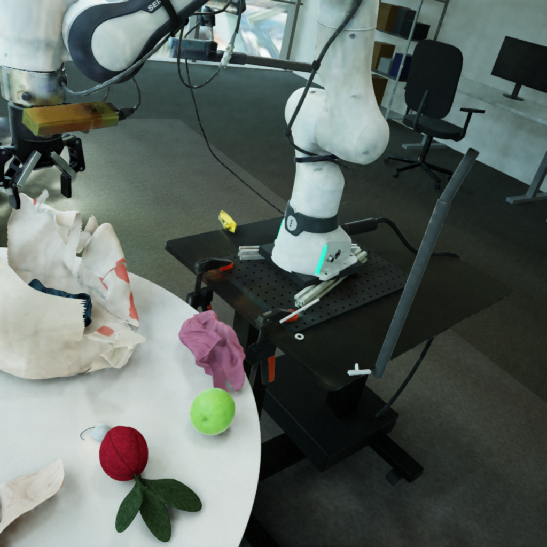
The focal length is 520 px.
Query: Need depth of the cream bag at (38, 319) from the camera.
A: 81 cm B: 37 cm
Result: A
Query: Work out how much farther the point at (390, 515) lies from the camera than the green toy fruit at (205, 416) does.
A: 130 cm B: 84 cm
Result: B
Query: Roughly how far is the cream bag at (38, 319) from the red radish at (119, 450) in the actual scene?
A: 24 cm B: 44 cm C: 148 cm D: 81 cm
Result: A
Query: Relative to the camera, is the point at (427, 249) farther off than the red radish at (119, 450)?
A: Yes B: No
Result: A
Query: Which one's further back, the point at (412, 541) or the point at (30, 273)?
A: the point at (30, 273) B: the point at (412, 541)
Result: B
Query: Quick one: depth of the point at (545, 473)?
A: 119 cm B: 196 cm C: 73 cm D: 321 cm
Result: B
